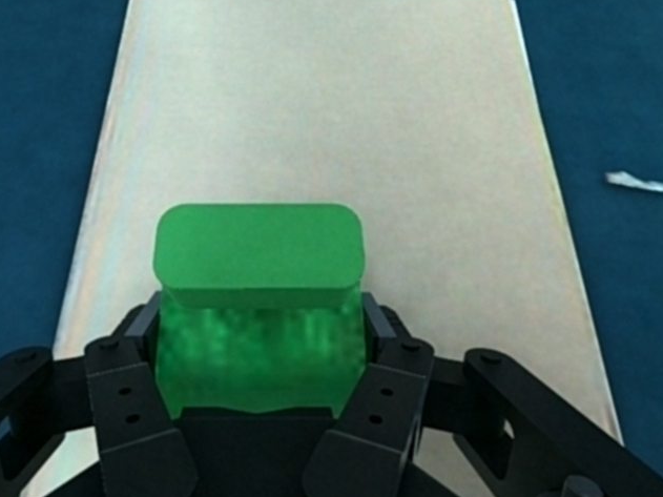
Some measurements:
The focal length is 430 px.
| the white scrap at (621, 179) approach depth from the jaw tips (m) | 0.059 |
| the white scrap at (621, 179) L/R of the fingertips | right |
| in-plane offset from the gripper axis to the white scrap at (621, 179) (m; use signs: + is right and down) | (0.168, -0.042) |
